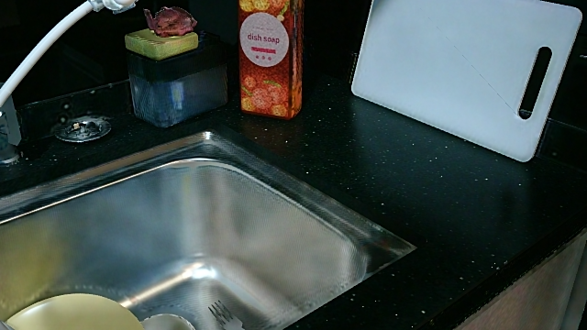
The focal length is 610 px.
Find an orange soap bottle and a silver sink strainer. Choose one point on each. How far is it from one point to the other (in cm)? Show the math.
Orange soap bottle: pixel (276, 23), depth ~ 87.3 cm
Silver sink strainer: pixel (72, 132), depth ~ 88.9 cm
Difference across the image ~ 33.4 cm
Depth difference = 88.9 - 87.3 = 1.6 cm
Total distance = sqrt(difference across the image**2 + depth difference**2) = sqrt(33.4**2 + 1.6**2) = 33.4 cm
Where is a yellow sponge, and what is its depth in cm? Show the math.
Position in the image: (160, 49)
Edge pixels: (124, 42), (196, 48)
Size in pixels = sqrt((196 - 124)**2 + (48 - 42)**2) = 72 px
Physical size ~ 10.1 cm
Depth = focal length * physical size / size in pixels = 610 * 10.1 / 72 = 85.6 cm
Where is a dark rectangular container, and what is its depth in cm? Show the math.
Position in the image: (201, 92)
Edge pixels: (133, 102), (227, 92)
Size in pixels = sqrt((227 - 133)**2 + (102 - 92)**2) = 95 px
Physical size ~ 14.9 cm
Depth = focal length * physical size / size in pixels = 610 * 14.9 / 95 = 95.7 cm
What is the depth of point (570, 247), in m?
0.801
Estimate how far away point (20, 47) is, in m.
0.819
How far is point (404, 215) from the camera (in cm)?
71.7
